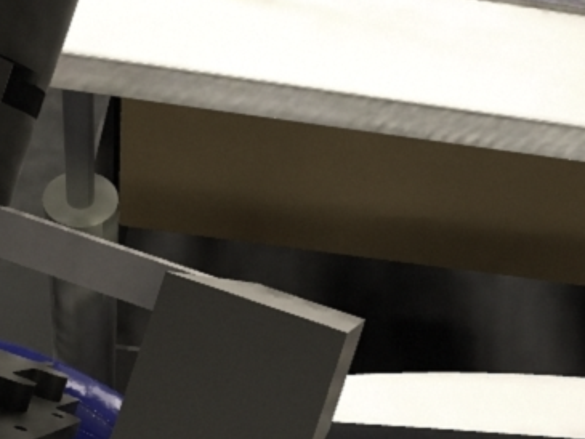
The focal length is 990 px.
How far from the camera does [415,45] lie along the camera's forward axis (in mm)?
407

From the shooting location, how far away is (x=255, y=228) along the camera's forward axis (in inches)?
26.83

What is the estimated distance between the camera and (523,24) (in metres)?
0.426

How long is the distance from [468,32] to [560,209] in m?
0.266

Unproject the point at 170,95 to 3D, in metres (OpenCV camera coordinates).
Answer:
(-0.048, -0.049, 0.386)

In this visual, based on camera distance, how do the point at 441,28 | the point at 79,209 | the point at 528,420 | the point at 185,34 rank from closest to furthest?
the point at 528,420, the point at 185,34, the point at 441,28, the point at 79,209

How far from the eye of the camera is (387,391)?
32.7 centimetres

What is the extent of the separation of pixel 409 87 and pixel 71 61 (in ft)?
0.430

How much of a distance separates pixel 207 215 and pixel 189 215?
0.040 ft

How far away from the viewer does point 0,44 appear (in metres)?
0.167

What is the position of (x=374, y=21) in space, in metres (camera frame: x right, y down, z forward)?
(0.034, -0.082, 0.413)

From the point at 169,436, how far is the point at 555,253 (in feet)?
1.952

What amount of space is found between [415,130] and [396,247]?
0.302 meters

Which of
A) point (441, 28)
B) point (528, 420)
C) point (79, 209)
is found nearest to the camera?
point (528, 420)

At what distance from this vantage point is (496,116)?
0.387m

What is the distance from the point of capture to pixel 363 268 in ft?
3.566

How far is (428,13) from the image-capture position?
0.422 metres

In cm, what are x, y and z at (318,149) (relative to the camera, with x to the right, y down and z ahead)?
(1.6, -4.4, 62.1)

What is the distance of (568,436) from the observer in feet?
1.068

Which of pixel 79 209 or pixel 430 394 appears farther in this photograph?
pixel 79 209

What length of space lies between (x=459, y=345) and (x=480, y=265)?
0.355 metres
